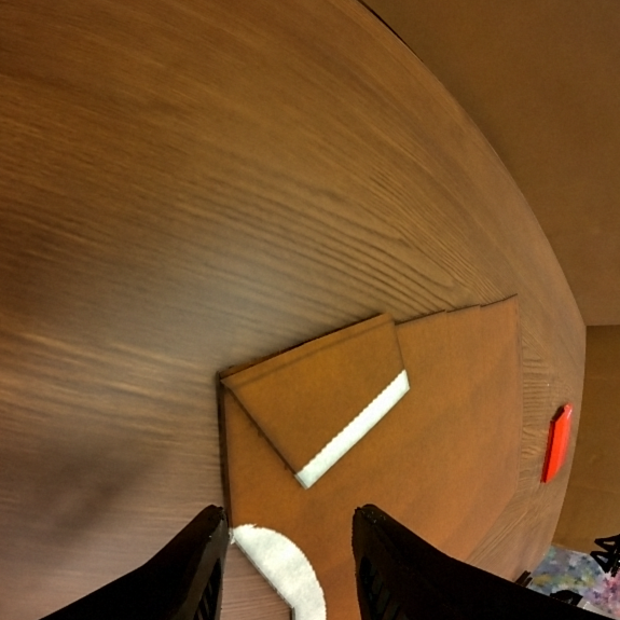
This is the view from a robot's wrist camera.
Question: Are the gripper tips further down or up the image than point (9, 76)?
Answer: down

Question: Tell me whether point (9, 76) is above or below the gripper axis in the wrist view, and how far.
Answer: 6.3 inches up

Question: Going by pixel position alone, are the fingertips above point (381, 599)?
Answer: yes

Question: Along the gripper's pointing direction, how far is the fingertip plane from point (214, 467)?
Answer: 2.9 inches

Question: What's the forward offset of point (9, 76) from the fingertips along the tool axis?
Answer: 2.3 inches

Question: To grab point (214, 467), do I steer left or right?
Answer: left

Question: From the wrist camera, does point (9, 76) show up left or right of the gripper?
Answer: left

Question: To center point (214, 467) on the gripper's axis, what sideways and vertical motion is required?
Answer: 1.3 inches left; 1.3 inches down

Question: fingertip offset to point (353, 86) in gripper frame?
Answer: 2.2 inches right; 7.8 inches up; 7.8 inches forward

